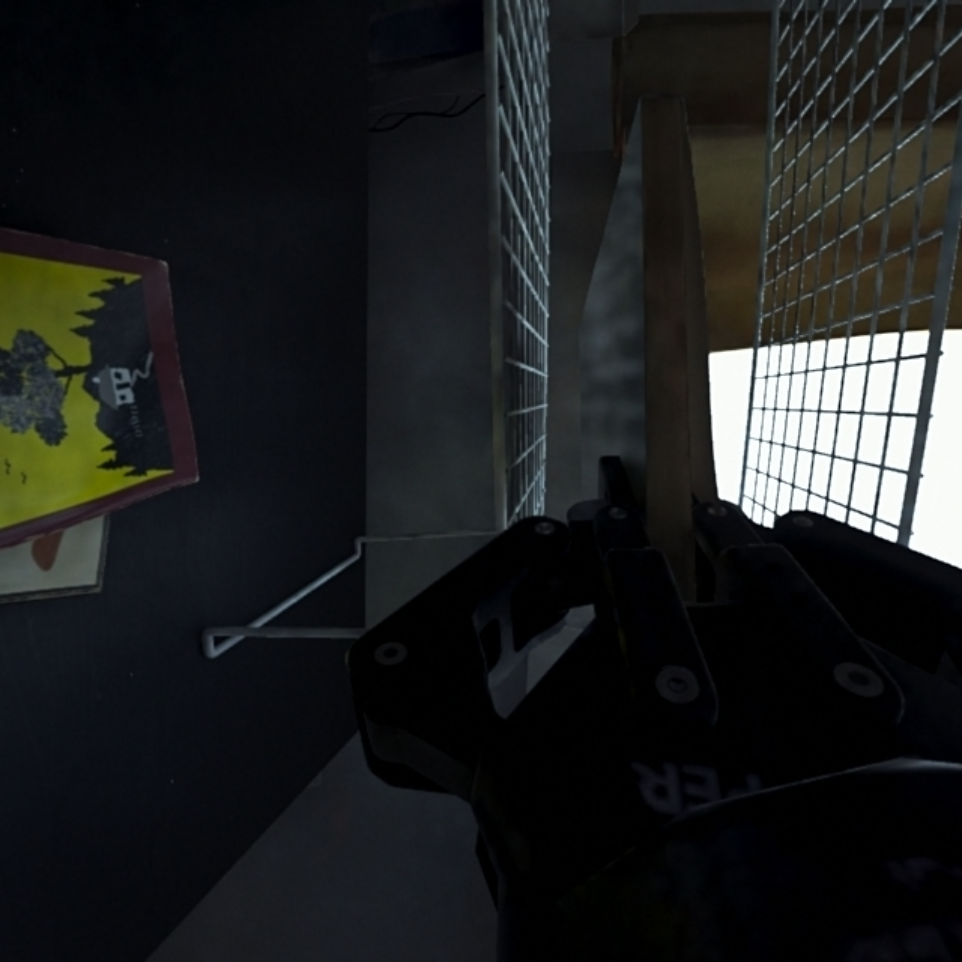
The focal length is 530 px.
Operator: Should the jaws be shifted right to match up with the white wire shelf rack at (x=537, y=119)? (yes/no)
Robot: No
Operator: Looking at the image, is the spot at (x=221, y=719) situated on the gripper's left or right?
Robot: Left
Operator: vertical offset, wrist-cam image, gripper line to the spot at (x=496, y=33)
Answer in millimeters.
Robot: Up 152mm
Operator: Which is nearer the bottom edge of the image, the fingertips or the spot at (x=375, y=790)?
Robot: The spot at (x=375, y=790)
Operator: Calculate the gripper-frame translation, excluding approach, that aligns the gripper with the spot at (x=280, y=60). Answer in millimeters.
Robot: Left 214mm, then up 191mm
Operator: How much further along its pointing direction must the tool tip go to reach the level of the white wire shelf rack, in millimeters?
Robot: Approx. 294mm
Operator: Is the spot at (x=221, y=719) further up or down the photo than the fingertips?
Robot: Down
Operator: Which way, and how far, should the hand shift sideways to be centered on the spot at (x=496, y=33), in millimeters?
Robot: Left 46mm
